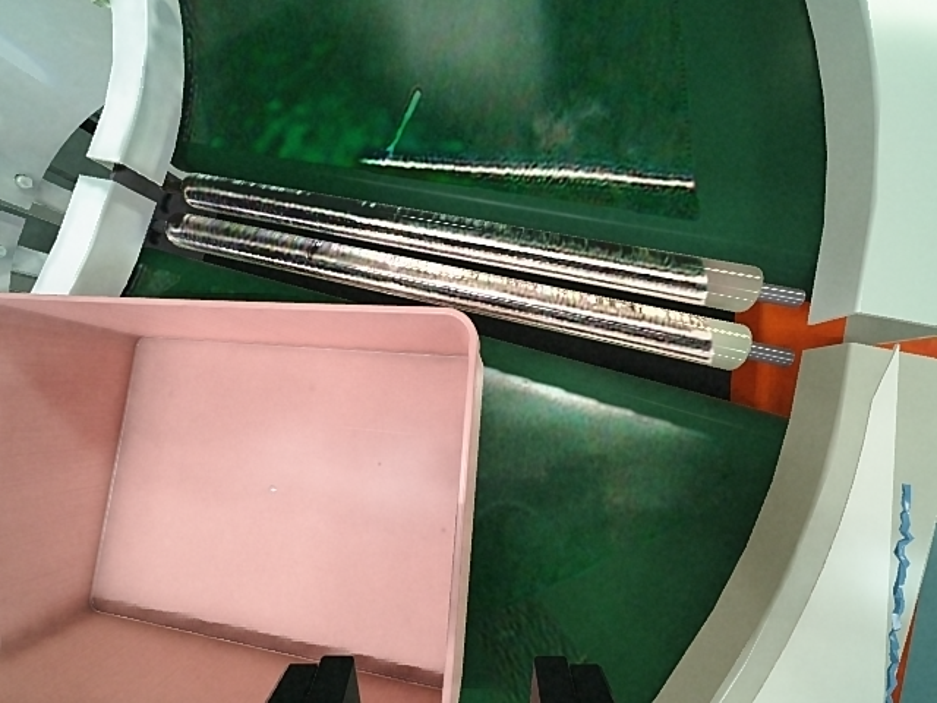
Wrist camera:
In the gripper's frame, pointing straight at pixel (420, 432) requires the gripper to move down.
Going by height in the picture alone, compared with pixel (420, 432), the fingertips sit lower.
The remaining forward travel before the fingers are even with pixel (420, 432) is 152 millimetres.
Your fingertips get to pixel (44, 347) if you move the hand 282 millimetres to the left, 22 millimetres up and 167 millimetres forward.
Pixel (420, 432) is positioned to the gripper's left.
